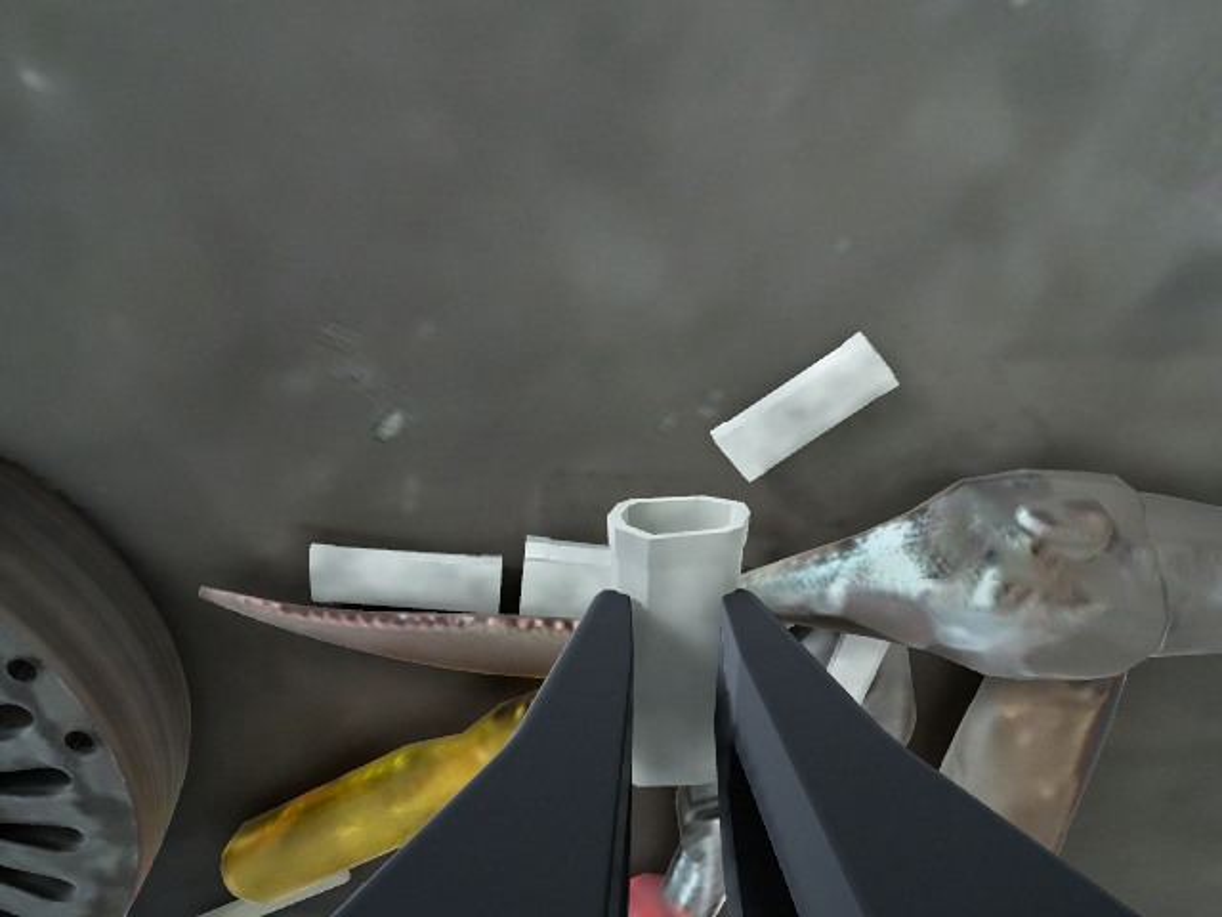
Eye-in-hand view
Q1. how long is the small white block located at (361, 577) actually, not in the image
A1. About 3.2 centimeters

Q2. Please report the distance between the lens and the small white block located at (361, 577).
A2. About 18.7 centimeters

